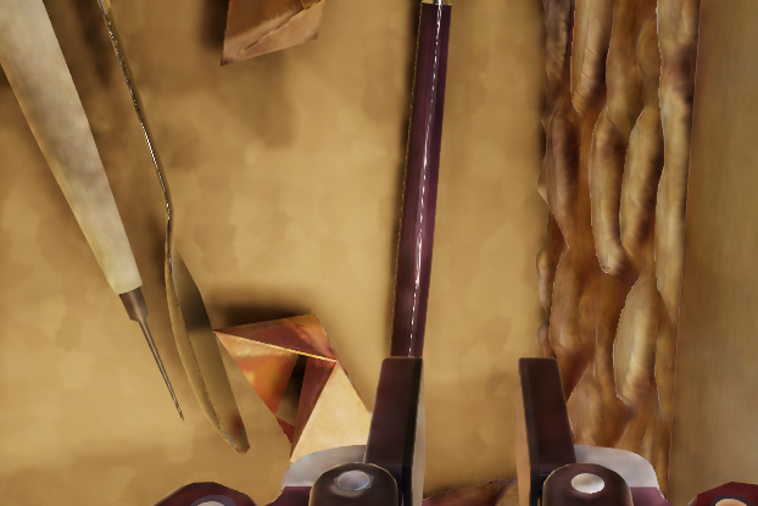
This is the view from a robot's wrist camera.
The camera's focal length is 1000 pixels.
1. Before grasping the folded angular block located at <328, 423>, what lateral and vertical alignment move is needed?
Relative to where the gripper currently aims, the folded angular block located at <328, 423> lies 3.5 centimeters to the left and 3.7 centimeters down.
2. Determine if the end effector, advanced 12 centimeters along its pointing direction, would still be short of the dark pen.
Nope.
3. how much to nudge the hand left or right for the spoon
To line the gripper up with the spoon, it needs to move 6.8 centimeters to the left.
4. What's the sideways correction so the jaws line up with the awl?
The horizontal offset in the image from the tool tip to the awl is 8.6 centimeters to the left.
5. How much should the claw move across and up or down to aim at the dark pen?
To center the dark pen on the tool axis, the gripper moves 1.2 centimeters to the left and 2.0 centimeters up.
